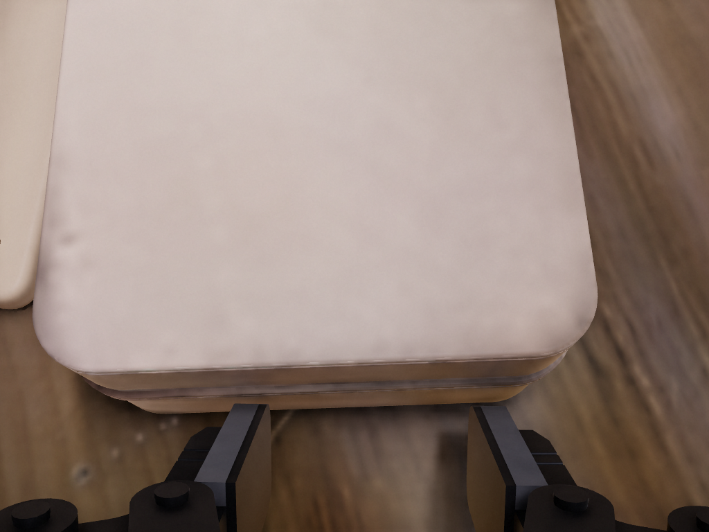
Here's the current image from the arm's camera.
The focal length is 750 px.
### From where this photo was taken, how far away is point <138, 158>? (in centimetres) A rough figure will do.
About 14 centimetres.

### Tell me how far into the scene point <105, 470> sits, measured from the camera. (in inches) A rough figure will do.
The depth is 7 inches.

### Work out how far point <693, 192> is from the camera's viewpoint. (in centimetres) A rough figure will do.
19 centimetres or so.

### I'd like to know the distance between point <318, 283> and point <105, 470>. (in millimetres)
Best guess: 79 millimetres.

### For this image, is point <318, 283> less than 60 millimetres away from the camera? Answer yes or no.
no

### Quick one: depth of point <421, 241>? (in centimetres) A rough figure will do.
13 centimetres from the camera.

